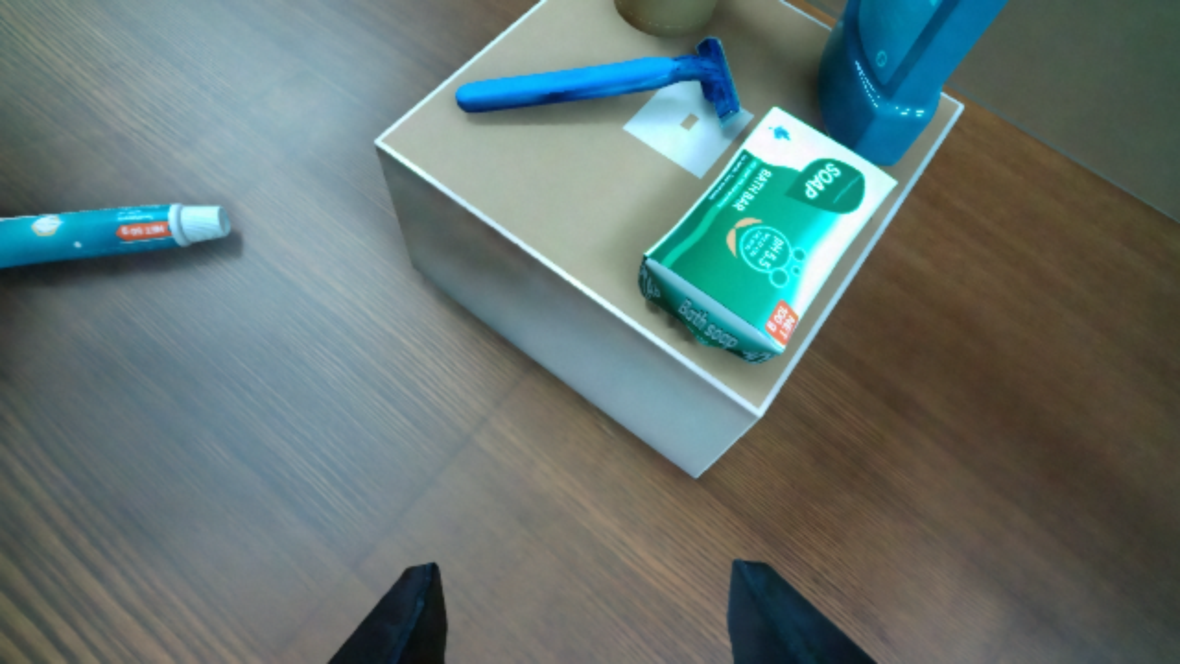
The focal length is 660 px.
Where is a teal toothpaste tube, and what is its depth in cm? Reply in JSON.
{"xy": [131, 231], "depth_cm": 32.3}
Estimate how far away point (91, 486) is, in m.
0.294
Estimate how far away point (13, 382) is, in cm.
30.9
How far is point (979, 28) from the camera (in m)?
0.211
